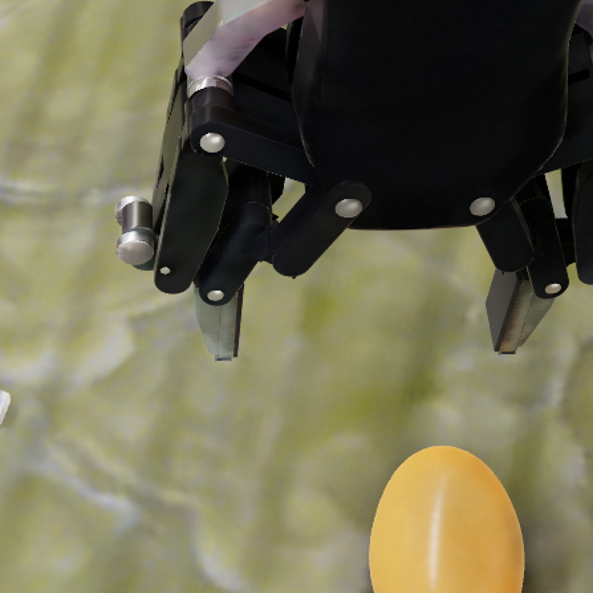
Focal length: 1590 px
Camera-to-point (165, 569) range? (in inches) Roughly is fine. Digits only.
20
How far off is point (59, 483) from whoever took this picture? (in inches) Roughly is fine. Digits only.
20
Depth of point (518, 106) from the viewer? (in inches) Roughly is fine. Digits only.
14
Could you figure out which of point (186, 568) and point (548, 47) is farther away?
point (186, 568)
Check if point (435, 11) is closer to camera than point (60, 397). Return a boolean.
True
